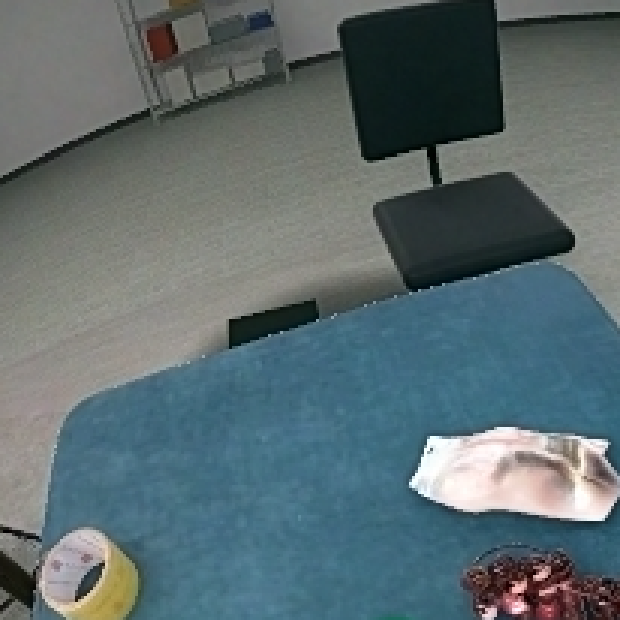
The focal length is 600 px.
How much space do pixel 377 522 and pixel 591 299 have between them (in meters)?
0.387

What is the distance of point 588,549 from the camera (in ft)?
1.391

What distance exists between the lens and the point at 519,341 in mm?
647

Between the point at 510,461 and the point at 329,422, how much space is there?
0.219 metres

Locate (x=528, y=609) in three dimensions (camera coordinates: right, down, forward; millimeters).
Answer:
(157, 225, 385)

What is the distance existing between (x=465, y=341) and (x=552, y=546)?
0.934 ft

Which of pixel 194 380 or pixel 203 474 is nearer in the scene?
pixel 203 474

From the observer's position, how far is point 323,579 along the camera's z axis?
0.484 m

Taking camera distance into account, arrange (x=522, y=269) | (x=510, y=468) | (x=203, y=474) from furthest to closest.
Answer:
1. (x=522, y=269)
2. (x=203, y=474)
3. (x=510, y=468)

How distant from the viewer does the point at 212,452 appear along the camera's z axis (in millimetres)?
650

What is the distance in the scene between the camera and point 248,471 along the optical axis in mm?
612

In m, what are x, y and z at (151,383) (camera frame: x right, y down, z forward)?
(-0.215, 0.090, 0.787)

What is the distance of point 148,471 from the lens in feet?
2.163

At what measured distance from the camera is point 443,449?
526mm

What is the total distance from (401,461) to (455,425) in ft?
0.223

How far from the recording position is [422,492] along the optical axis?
0.503 m
